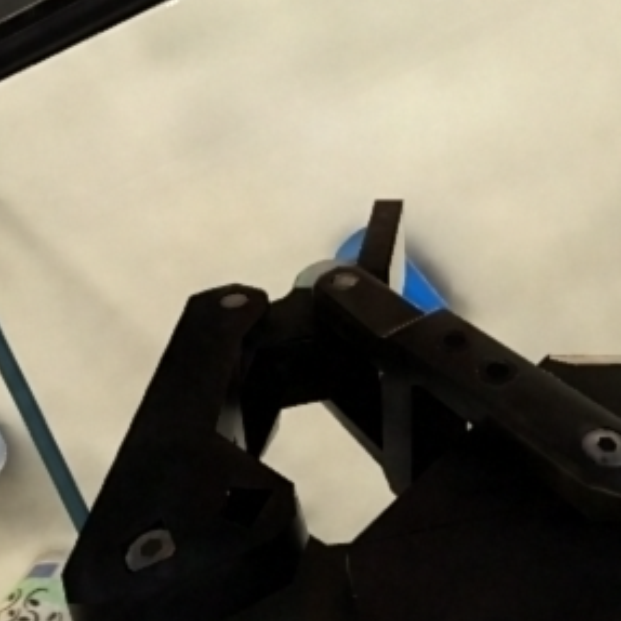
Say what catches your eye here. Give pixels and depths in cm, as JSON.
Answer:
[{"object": "cable", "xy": [18, 379], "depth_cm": 36.8}]

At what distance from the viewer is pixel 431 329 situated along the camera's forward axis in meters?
0.10

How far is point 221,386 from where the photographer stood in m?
0.10

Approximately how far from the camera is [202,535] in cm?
7.8

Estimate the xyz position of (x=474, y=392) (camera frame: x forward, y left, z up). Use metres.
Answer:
(0.085, -0.022, -0.011)

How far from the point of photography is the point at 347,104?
296 millimetres

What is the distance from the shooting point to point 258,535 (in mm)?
77

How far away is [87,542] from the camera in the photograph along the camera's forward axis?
0.262ft

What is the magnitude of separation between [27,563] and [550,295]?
44.9cm

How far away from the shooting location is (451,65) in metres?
0.27

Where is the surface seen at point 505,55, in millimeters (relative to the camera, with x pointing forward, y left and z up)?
(263, -86, 114)

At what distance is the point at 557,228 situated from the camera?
0.31 metres
